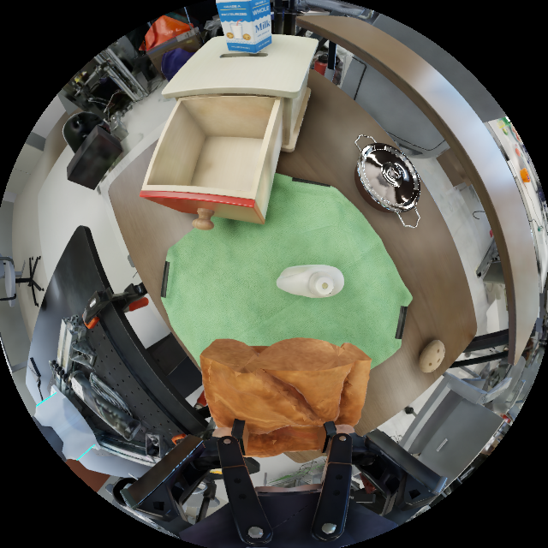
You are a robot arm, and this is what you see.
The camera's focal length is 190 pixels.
The wooden box at (278, 62) lies at roughly 4 inches from the camera.
The distance from the camera to the white detergent bottle at (327, 282) comes out to 5 inches.
The distance between the lens and the spotted potato at (433, 354) is 8 inches.
The silver pot lid at (385, 162) sits 8 inches from the camera.
The camera sees the spot at (336, 193) at a depth of 9 inches.
Relative to the camera, the spot at (364, 326) is deeper than the spot at (343, 401) by 5 inches.
